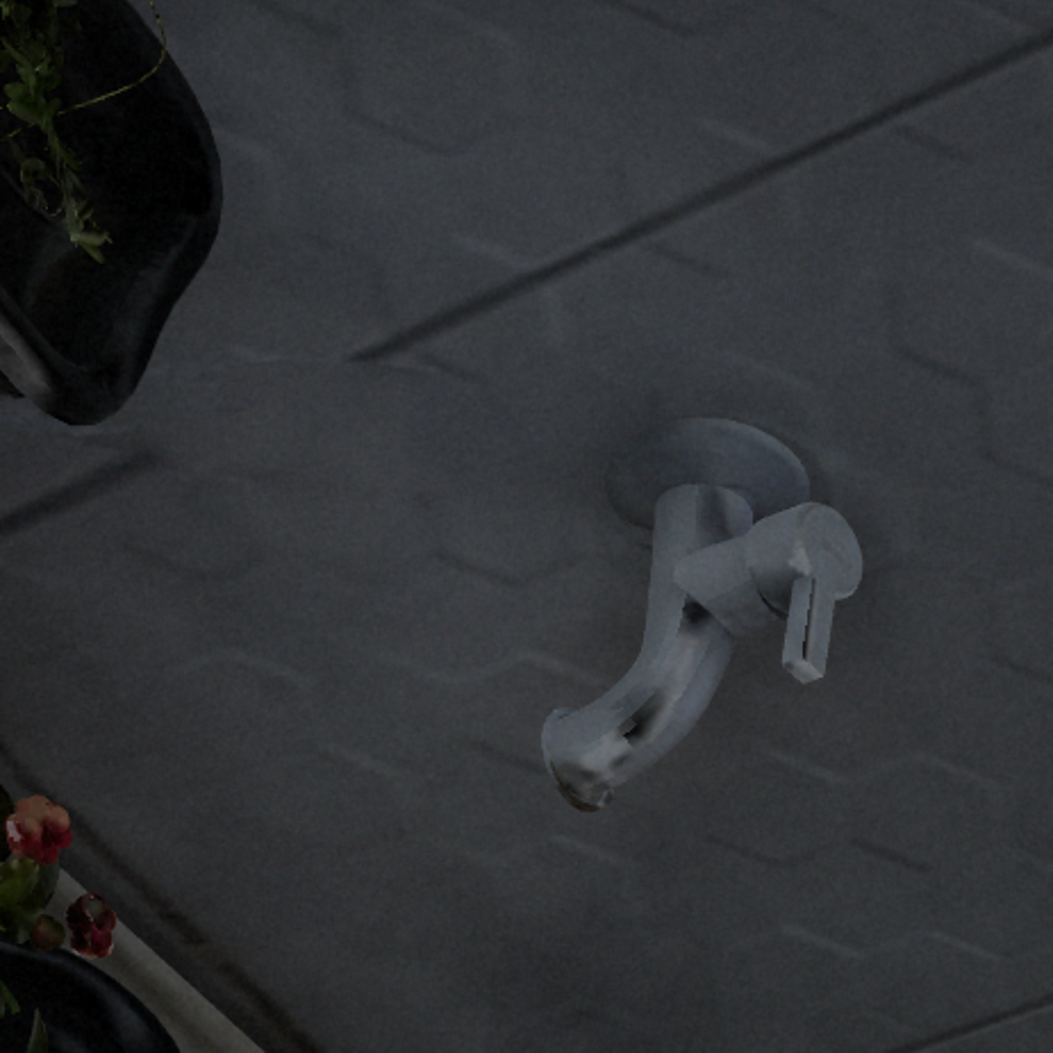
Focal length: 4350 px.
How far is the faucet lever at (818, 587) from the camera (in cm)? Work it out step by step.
Actual size: about 2.5 cm
Edge pixels: (773, 604), (861, 572)
Apparent size = sqrt((861 - 773)^2 + (604 - 572)^2) = 94 px
Distance = focal length * actual size / apparent size = 4350 * 2.5 / 94 = 115.7 cm
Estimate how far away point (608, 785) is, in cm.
113.0
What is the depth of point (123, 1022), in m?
1.23
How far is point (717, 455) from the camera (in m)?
1.17
